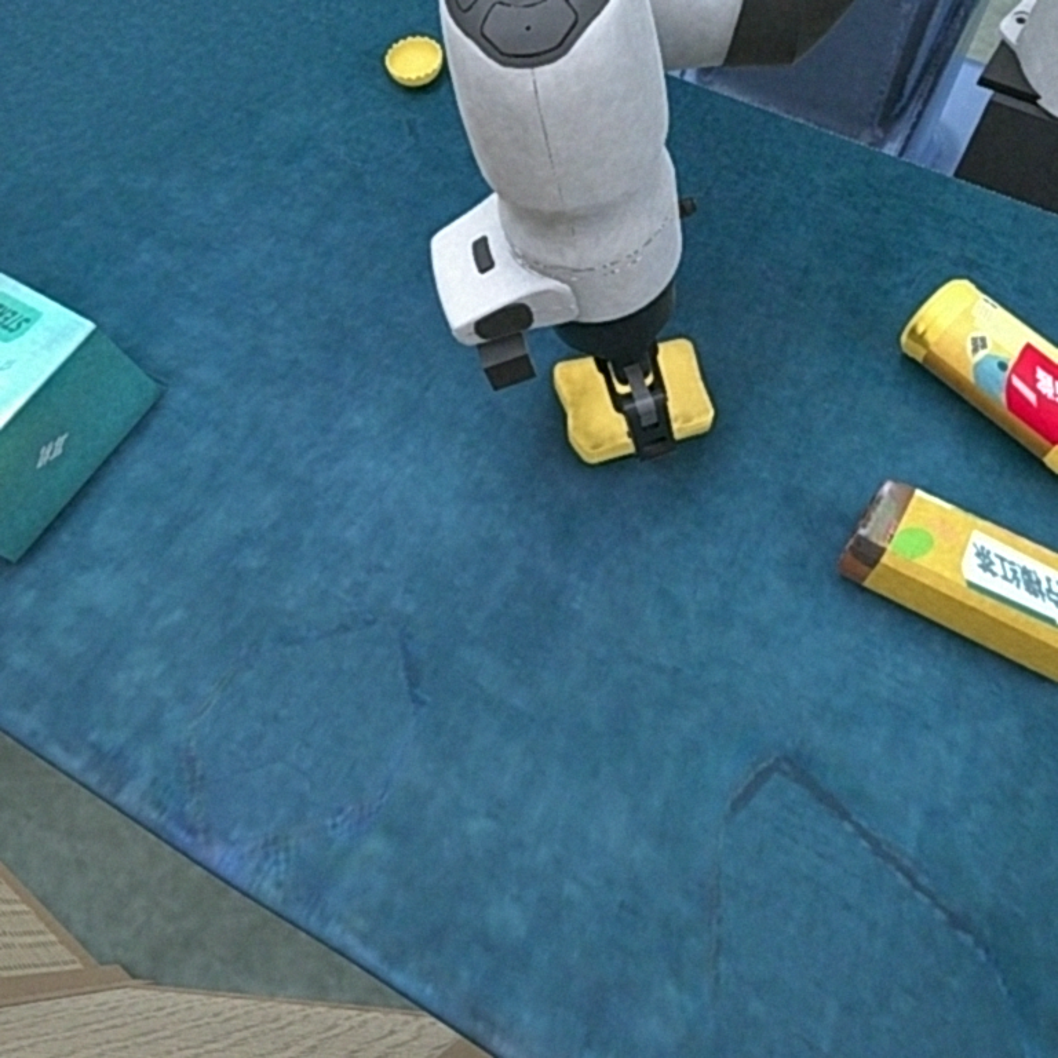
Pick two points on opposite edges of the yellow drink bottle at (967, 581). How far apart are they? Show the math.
Physical span ≈ 7.0 cm
Opposite edges: (945, 626), (995, 525)
Apparent span = √((995 - 945)² + (626 - 525)²) = 113 px
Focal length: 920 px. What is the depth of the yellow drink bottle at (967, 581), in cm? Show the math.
Depth = focal length · physical span / apparent span = 920 · 7.0 / 113 = 57.0 cm
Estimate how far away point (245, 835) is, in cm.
57.0
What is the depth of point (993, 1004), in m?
0.507
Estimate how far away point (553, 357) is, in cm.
68.9
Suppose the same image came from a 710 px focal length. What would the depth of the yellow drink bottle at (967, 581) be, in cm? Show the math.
Depth = focal length · physical span / apparent span = 710 · 7.0 / 113 = 44.0 cm
